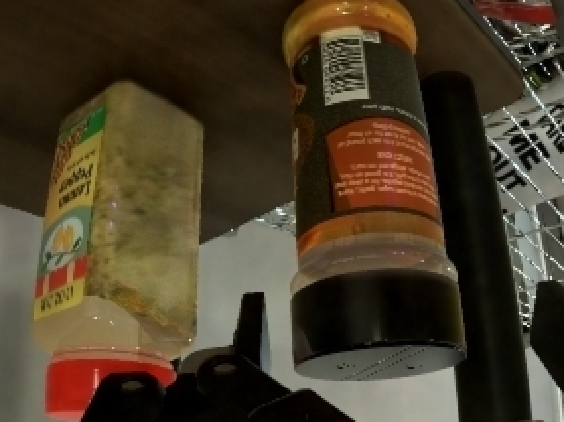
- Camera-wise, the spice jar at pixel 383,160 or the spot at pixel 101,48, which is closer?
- the spice jar at pixel 383,160
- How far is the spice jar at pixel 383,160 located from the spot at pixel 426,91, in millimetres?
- 97 mm
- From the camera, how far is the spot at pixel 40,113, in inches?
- 10.9 in
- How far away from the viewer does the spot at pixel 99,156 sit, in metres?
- 0.236 m
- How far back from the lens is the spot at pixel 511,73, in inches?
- 10.2 in
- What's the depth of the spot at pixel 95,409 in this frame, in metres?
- 0.100 m
